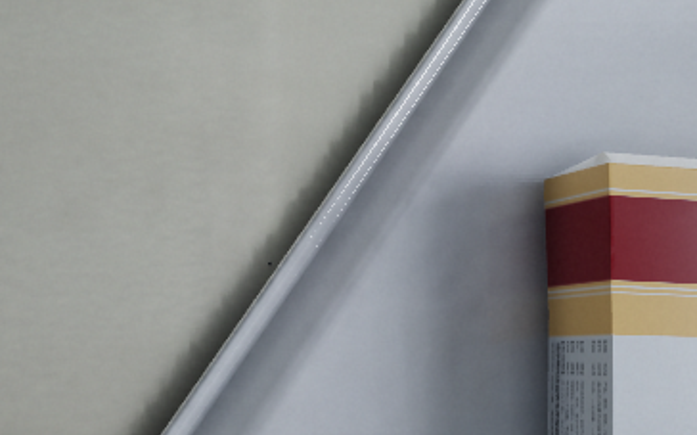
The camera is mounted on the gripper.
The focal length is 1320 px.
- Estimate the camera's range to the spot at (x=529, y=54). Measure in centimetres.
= 35.1
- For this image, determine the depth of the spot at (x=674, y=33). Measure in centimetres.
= 37.0
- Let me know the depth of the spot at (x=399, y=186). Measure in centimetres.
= 33.5
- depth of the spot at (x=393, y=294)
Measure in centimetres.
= 32.7
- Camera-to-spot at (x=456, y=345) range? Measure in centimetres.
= 33.2
